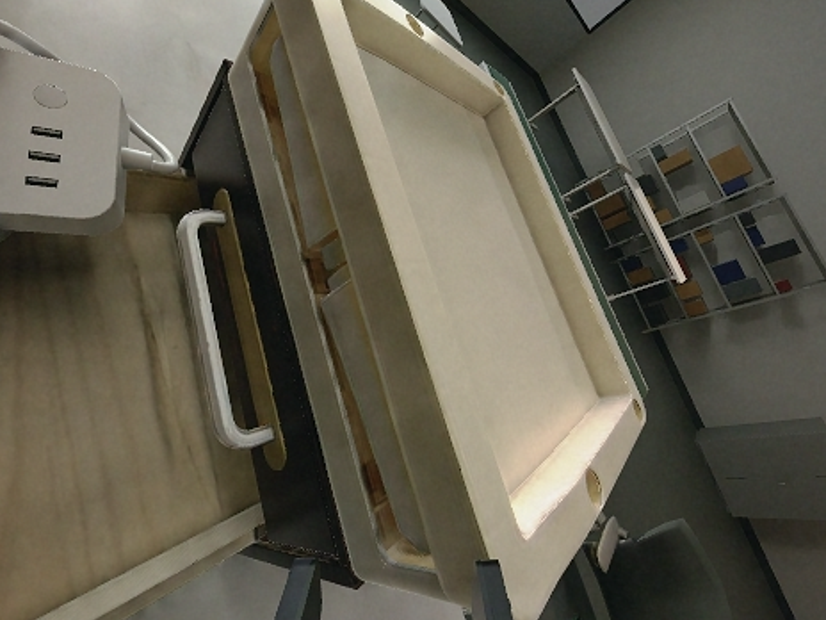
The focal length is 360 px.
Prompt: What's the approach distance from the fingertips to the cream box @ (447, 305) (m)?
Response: 0.121 m

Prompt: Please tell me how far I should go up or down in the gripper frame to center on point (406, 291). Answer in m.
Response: up 0.069 m

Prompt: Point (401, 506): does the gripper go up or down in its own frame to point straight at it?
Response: down

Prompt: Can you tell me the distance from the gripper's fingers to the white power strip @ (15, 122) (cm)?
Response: 26.3 cm

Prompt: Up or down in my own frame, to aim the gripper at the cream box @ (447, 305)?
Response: up

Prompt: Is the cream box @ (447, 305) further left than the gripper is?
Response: no

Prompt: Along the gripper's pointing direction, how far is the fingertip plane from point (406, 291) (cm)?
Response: 6.4 cm

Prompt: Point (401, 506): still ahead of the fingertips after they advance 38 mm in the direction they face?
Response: yes

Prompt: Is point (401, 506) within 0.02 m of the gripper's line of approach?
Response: no

